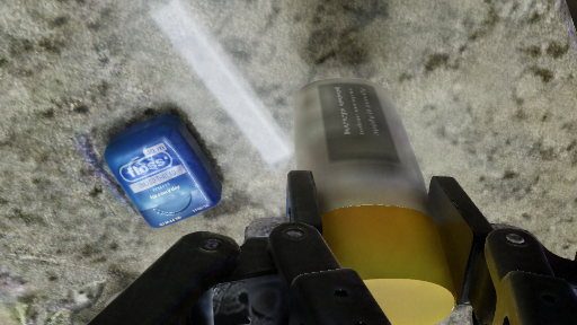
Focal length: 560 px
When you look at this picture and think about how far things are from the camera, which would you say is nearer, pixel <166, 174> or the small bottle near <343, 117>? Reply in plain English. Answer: Comparing pixel <166, 174> with the small bottle near <343, 117>, the nearer to the camera is the small bottle near <343, 117>.
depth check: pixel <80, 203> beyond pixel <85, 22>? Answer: yep
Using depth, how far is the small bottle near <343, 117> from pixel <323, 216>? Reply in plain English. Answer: distance from the small bottle near <343, 117> to pixel <323, 216> is roughly 2 inches
